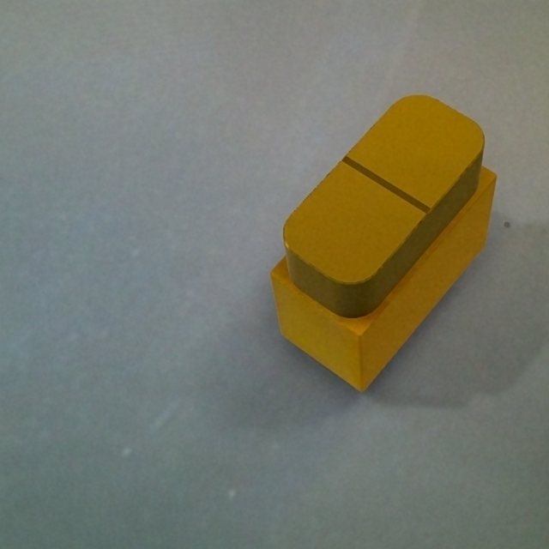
Query: Depth reading at the yellow block at pixel column 378, row 219 (centimetres)? A rough figure will do. Don't use digits.
Result: twenty-seven centimetres
Query: Estimate how far from the lens point column 411, row 209 is. (Unit: centimetres) A rough figure will do. Don't use digits.
Result: twenty-seven centimetres
Query: the depth at point column 485, row 186 (centimetres)? A rough figure will do. Don't use digits.
Result: twenty-nine centimetres
Query: From this vantage point, how far off is point column 398, row 114 (centimetres)? A rough figure will do. Don't use digits.
Result: twenty-eight centimetres
